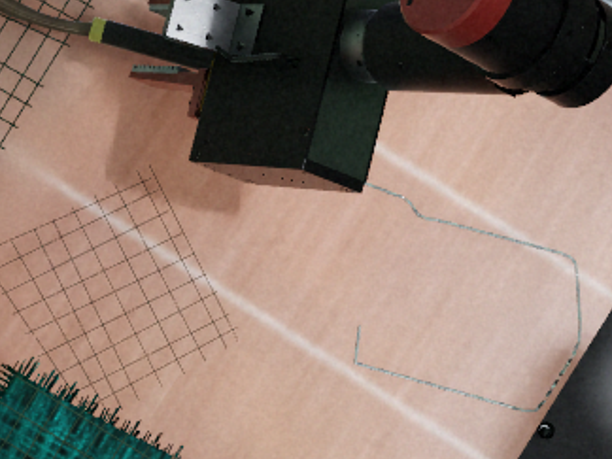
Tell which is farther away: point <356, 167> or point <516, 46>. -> Point <356, 167>
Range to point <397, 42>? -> 1.097 meters
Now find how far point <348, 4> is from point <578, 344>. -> 0.265 meters
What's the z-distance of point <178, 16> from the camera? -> 1.174 meters
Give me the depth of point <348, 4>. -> 1.135 meters
